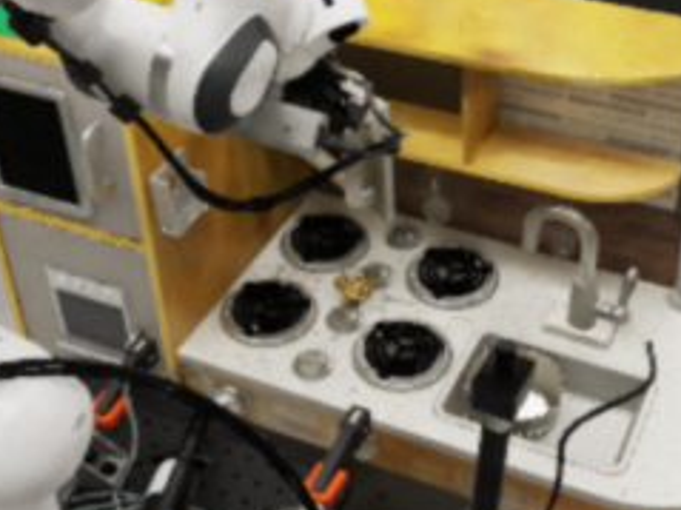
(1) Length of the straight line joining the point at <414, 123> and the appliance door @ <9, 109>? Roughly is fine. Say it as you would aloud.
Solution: fifty centimetres
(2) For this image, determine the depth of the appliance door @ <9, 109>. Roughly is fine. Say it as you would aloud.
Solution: one hundred forty-five centimetres
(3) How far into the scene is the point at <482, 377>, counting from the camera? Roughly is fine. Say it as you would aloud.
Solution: eighty-six centimetres
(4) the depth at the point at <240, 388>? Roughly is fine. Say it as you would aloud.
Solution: one hundred fifty-eight centimetres
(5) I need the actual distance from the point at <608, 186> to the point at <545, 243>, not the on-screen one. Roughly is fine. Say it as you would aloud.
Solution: twenty-eight centimetres
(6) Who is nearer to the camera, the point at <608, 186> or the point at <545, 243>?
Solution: the point at <608, 186>
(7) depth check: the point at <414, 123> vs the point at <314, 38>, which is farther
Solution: the point at <414, 123>
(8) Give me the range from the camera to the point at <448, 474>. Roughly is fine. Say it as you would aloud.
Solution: one hundred forty-nine centimetres
